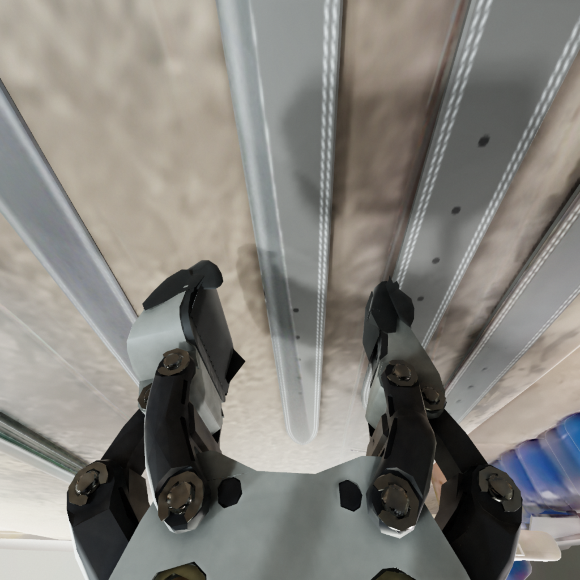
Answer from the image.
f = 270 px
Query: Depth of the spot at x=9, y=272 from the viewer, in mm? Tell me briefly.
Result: The camera sees the spot at x=9, y=272 at a depth of 147 mm.
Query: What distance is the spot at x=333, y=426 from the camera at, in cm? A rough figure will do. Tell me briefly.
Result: The estimated depth of the spot at x=333, y=426 from the camera is 29 cm.
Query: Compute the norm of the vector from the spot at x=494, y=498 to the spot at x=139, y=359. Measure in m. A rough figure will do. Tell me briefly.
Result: Between the spot at x=494, y=498 and the spot at x=139, y=359, the distance is 0.10 m.
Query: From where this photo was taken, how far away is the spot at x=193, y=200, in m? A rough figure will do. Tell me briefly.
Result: The camera sees the spot at x=193, y=200 at a depth of 0.11 m.
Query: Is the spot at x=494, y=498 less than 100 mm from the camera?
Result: yes
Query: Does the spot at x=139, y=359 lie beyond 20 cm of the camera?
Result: no
